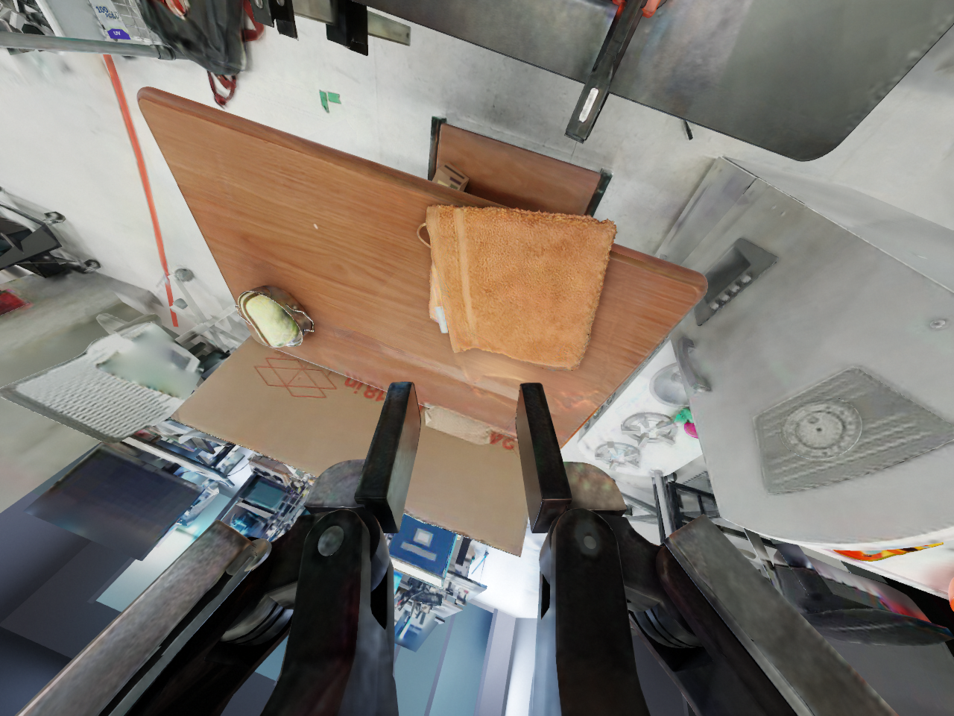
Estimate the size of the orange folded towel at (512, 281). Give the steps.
Physical size ≈ 17.9 cm
Endpoints: (430, 266), (599, 298)
Size in pixels = sqrt((599 - 430)^2 + (298 - 266)^2) = 172 px
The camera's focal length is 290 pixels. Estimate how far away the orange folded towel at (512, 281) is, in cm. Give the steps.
Distance = focal length * physical size / size in pixels = 290 * 17.9 / 172 = 30.2 cm
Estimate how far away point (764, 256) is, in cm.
42.8
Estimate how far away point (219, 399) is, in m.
0.485
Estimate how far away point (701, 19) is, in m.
0.190
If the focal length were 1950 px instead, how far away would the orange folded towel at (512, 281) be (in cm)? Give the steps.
Distance = focal length * physical size / size in pixels = 1950 * 17.9 / 172 = 202.9 cm
